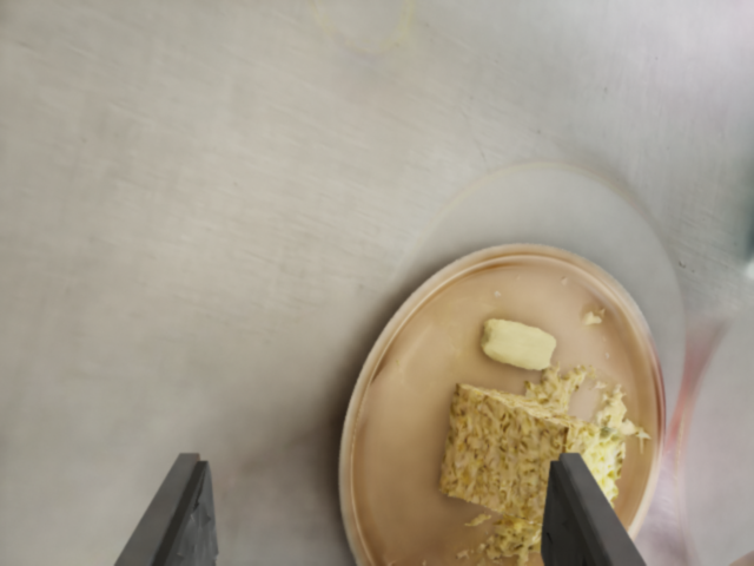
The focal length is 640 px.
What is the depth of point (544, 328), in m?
0.482
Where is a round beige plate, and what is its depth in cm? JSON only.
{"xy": [407, 508], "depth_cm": 43.0}
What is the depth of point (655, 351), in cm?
51.0
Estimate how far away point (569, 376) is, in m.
0.488
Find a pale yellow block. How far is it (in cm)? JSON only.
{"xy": [531, 346], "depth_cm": 45.9}
